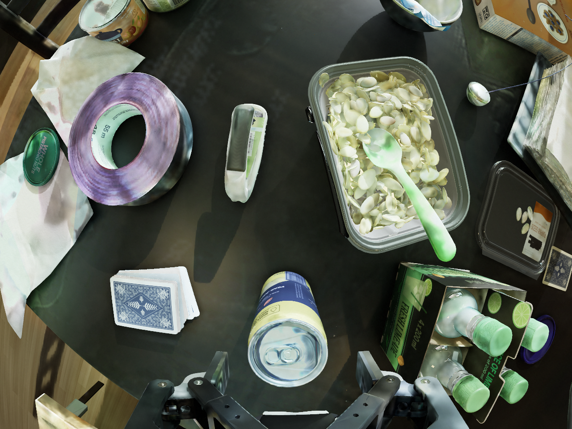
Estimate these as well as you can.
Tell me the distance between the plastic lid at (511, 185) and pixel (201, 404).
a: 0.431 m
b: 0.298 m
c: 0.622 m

a

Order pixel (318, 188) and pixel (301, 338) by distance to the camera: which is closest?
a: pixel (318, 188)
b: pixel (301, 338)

b

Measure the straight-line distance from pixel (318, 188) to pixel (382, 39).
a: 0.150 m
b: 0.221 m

b

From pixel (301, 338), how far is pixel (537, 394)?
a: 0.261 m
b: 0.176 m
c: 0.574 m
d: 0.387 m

c

